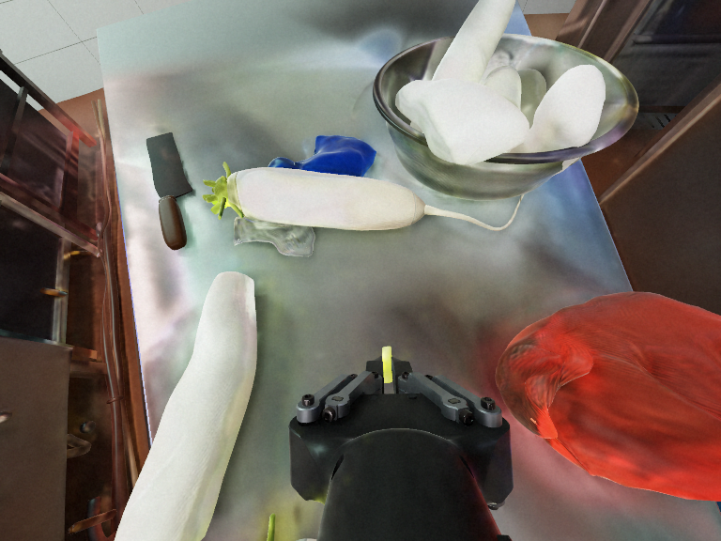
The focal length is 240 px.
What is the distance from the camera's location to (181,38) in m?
0.75

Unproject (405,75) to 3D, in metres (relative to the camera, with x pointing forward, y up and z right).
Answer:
(0.390, 0.314, 0.072)

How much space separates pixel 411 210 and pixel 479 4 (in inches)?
12.43

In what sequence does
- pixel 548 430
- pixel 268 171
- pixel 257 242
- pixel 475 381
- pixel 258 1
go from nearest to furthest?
1. pixel 548 430
2. pixel 475 381
3. pixel 268 171
4. pixel 257 242
5. pixel 258 1

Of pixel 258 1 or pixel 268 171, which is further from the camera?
pixel 258 1

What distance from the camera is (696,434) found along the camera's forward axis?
5.40 inches

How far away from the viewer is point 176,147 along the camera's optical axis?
0.47 metres

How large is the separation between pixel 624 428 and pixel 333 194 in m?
0.32

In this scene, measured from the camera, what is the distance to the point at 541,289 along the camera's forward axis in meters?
0.29

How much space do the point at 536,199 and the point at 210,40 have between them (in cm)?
99.0

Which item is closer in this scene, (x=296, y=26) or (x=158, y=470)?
(x=158, y=470)

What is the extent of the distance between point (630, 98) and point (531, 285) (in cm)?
24.1

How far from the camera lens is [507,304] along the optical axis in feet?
0.93

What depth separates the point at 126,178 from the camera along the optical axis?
439 mm

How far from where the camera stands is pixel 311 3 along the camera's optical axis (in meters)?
0.83

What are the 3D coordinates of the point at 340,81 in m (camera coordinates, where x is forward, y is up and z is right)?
(0.562, 0.439, -0.047)

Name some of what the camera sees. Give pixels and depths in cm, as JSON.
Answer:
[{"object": "kitchen knife", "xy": [174, 180], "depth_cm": 41.7}, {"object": "peeled white radish", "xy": [223, 360], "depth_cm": 22.8}]

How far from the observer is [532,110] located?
35.1 cm
